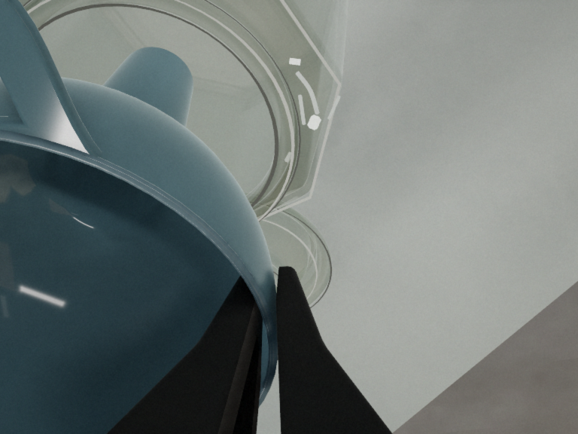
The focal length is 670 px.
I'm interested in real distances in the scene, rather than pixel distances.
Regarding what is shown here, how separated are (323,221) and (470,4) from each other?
146 mm

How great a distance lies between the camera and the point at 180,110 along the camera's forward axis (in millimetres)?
198

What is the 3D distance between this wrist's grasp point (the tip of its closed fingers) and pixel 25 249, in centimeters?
7.9

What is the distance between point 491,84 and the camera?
31.9 cm

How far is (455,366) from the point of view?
456 mm

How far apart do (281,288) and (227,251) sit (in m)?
0.018

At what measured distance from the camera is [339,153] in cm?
35.3

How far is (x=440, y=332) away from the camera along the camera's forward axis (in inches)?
17.13

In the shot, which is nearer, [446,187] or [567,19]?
[567,19]

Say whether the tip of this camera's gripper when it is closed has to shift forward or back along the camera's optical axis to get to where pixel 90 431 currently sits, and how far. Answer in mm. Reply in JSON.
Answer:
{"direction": "forward", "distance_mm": 28}

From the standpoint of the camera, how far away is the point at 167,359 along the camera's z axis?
184 millimetres

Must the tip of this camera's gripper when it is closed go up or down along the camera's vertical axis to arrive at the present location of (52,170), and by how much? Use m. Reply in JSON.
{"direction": "up", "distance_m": 0.028}

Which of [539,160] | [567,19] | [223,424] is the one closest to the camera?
[223,424]

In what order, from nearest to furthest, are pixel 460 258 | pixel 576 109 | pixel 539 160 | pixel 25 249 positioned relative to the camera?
pixel 25 249 → pixel 576 109 → pixel 539 160 → pixel 460 258

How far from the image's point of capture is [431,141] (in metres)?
0.343

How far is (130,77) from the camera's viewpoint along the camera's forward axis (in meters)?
0.194

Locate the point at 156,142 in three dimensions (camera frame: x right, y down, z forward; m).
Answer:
(-0.024, -0.013, 0.121)

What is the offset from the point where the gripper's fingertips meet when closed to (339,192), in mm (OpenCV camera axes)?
(32, -29, 221)

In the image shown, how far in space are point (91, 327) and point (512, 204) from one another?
0.251m

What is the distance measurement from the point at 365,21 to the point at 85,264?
0.180m

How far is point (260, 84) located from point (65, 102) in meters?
0.092

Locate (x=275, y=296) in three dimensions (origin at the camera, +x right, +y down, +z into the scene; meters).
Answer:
(-0.003, 0.016, 0.138)

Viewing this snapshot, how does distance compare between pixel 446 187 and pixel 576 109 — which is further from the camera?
pixel 446 187

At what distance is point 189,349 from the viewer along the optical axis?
182mm

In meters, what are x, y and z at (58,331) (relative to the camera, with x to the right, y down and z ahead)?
(-0.065, 0.032, 0.189)

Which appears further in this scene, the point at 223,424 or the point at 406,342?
the point at 406,342

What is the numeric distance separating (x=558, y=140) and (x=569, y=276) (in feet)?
0.322
